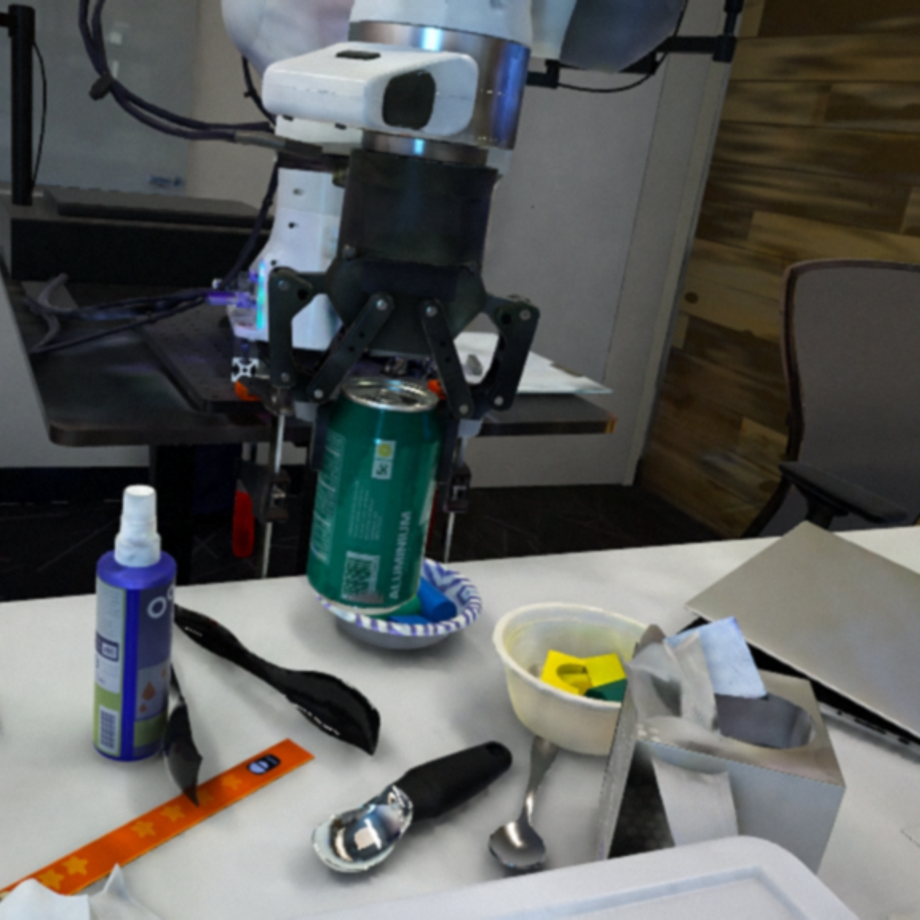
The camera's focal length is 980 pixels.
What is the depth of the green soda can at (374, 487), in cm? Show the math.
Physical span ≈ 13.1 cm
Edges: (355, 613), (392, 380)
Apparent span = √((392 − 355)² + (613 − 380)²) = 236 px
Distance from the camera = focal length × physical span ÷ apparent span = 980 × 13.1 ÷ 236 = 54.4 cm
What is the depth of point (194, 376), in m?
1.004
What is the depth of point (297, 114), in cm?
42.2
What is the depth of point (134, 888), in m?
0.558
